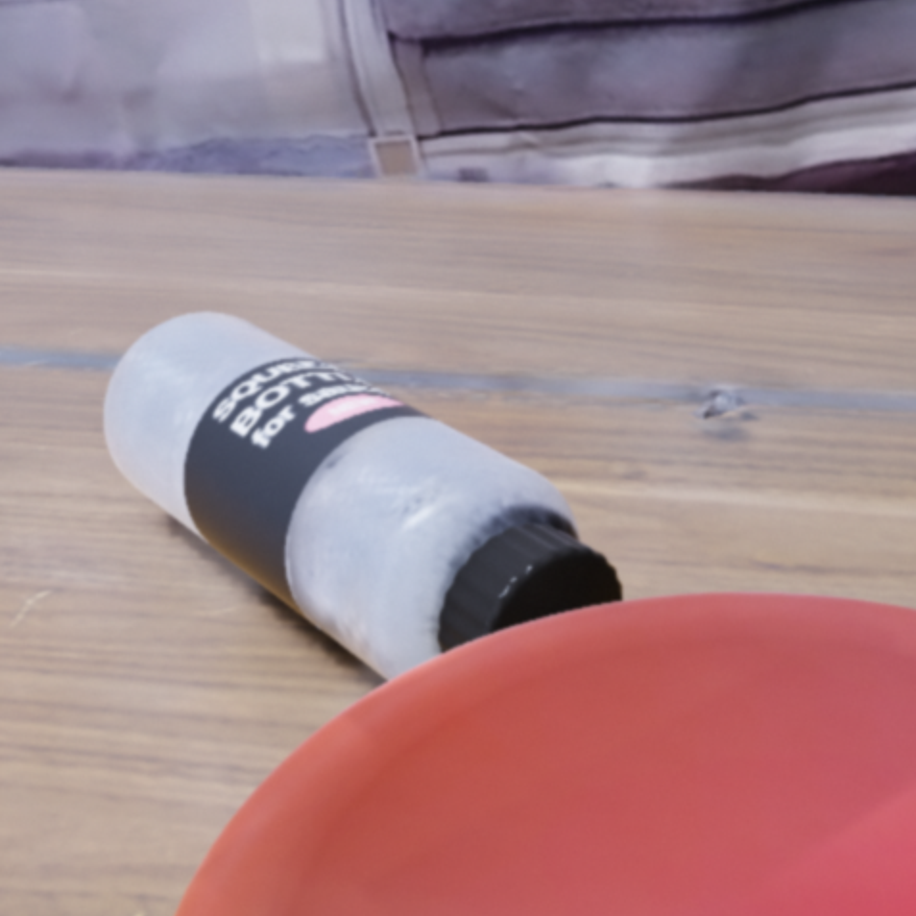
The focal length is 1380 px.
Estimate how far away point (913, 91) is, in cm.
70.9
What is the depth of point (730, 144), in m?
0.72
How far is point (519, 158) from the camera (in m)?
0.76
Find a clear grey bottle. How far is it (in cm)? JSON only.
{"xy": [379, 548], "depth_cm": 31.2}
